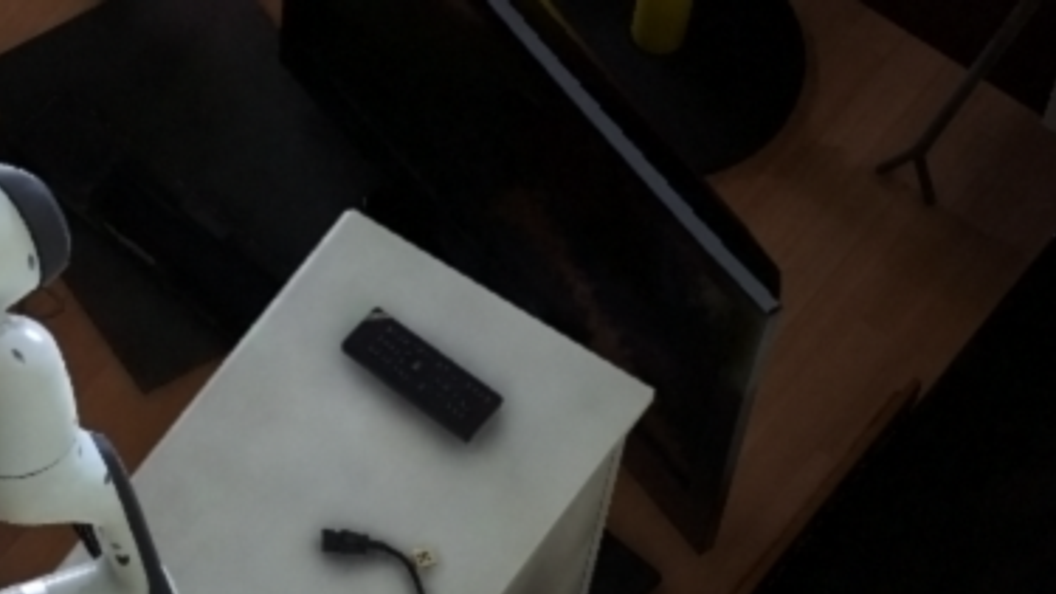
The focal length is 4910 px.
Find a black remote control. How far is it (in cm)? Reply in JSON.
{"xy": [435, 375], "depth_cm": 476.5}
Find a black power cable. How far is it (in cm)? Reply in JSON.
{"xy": [333, 541], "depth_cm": 468.6}
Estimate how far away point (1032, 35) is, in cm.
559.4
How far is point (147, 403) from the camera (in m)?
5.49
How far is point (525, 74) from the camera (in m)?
5.10
